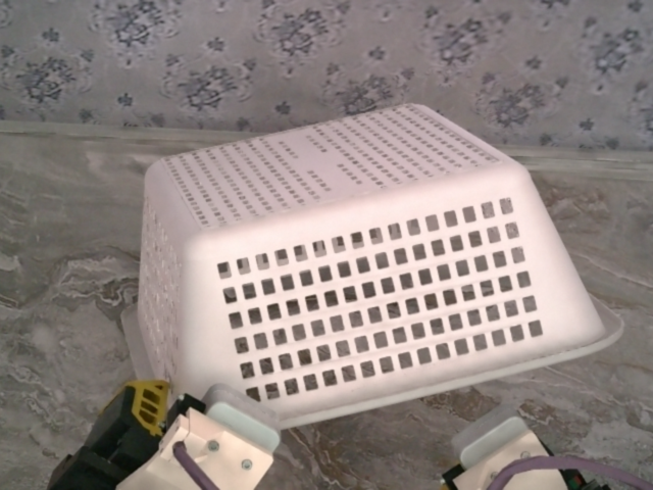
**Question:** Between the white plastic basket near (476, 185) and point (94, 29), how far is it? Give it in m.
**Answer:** 0.42

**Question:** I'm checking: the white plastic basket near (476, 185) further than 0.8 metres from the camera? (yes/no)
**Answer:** yes

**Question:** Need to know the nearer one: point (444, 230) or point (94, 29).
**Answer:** point (444, 230)

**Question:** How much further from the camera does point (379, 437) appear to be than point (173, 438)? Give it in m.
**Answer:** 0.39

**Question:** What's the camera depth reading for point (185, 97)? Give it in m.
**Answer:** 1.56

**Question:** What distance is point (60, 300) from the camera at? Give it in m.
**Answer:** 1.46

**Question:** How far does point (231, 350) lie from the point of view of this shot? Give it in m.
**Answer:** 1.15

